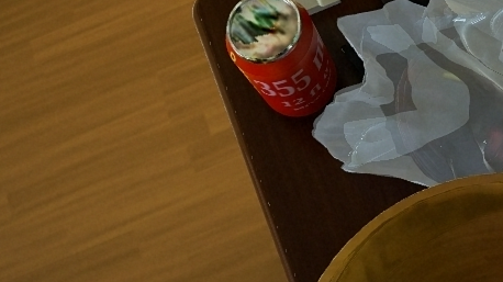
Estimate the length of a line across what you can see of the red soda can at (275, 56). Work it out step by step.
True span: about 6.3 cm
Edge pixels: (243, 74), (318, 34)
Span in pixels = sqrt((318 - 243)^2 + (74 - 34)^2) = 85 px
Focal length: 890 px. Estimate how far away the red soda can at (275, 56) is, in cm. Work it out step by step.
Distance = focal length * true span / span in pixels = 890 * 6.3 / 85 = 66.0 cm
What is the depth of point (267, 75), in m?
0.65
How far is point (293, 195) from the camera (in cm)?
73.9
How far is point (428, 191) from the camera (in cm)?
58.6
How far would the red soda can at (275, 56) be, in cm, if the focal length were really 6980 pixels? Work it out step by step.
Distance = focal length * true span / span in pixels = 6980 * 6.3 / 85 = 517.3 cm
